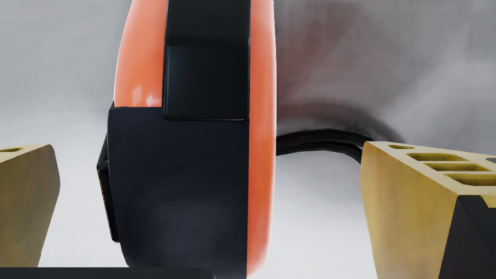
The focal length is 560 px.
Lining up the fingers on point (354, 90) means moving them 2 inches right and 0 inches up.
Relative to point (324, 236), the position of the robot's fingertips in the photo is higher.
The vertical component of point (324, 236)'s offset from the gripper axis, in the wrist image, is 3 inches down.
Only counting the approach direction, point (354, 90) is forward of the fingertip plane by 2 inches.
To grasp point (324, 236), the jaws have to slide right.
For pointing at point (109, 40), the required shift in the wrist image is up.
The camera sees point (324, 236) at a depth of 10 inches.
